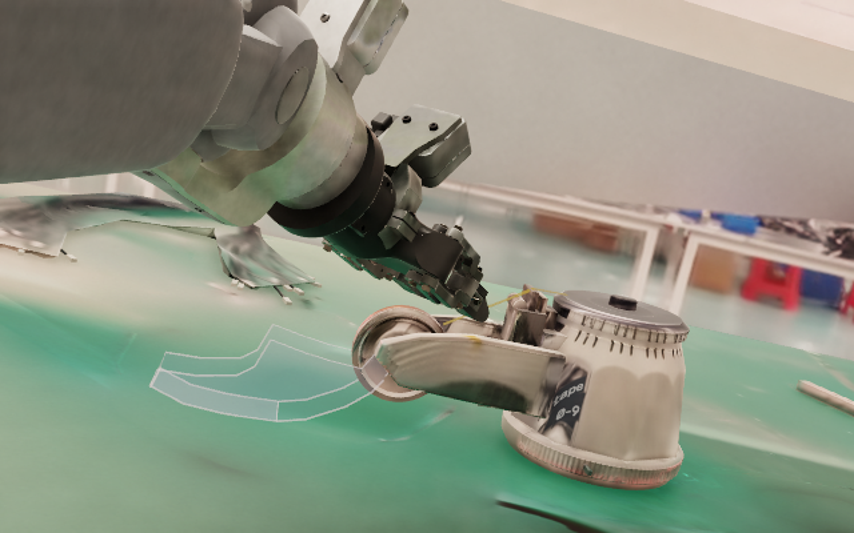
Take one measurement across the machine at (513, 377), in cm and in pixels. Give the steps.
True size ≈ 26.0 cm
Edges: (379, 361), (681, 399)
Size in pixels = √((681 - 379)² + (399 - 361)²) = 304 px
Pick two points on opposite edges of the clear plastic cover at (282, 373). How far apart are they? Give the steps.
True size ≈ 18.8 cm
Edges: (163, 357), (376, 387)
Size in pixels = √((376 - 163)² + (387 - 357)²) = 215 px
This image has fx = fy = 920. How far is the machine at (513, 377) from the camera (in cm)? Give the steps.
Distance = focal length · true size / size in pixels = 920 · 26.0 / 304 = 78.7 cm
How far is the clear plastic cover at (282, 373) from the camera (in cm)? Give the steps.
Distance = focal length · true size / size in pixels = 920 · 18.8 / 215 = 80.4 cm
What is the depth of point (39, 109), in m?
0.217
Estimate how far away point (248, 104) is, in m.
0.358
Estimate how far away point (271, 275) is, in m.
1.276
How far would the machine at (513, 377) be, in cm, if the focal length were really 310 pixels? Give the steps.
Distance = focal length · true size / size in pixels = 310 · 26.0 / 304 = 26.5 cm
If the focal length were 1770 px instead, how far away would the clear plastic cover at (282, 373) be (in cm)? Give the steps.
Distance = focal length · true size / size in pixels = 1770 · 18.8 / 215 = 154.8 cm
